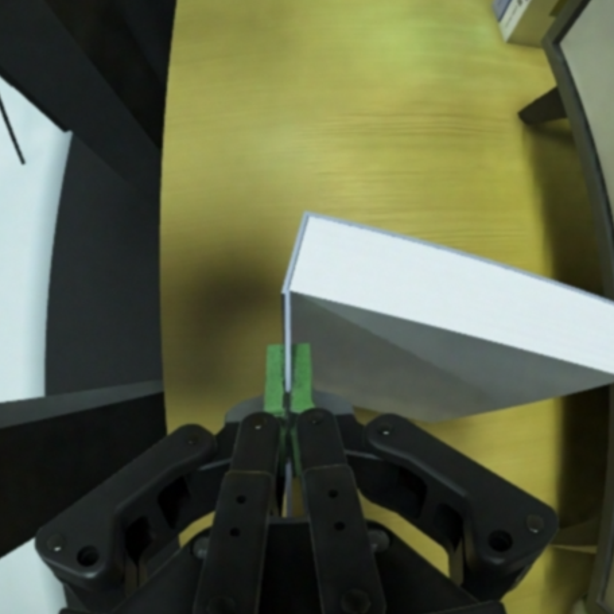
**Question:** Compare the depth of the open book @ (404, 302) and the point at (143, 226). Which is farther? Reply in plain English.
**Answer:** Between the open book @ (404, 302) and the point at (143, 226), the more distant from the lens is the point at (143, 226).

**Question:** Is the point at (362, 244) in excess of 0.078 m from the lens? True or false?
**Answer:** True

**Question:** Depth to the point at (368, 115), please. (in meters) No need to be exact. Reply in plain English.
**Answer:** The scene depth at the point at (368, 115) is 0.43 m.

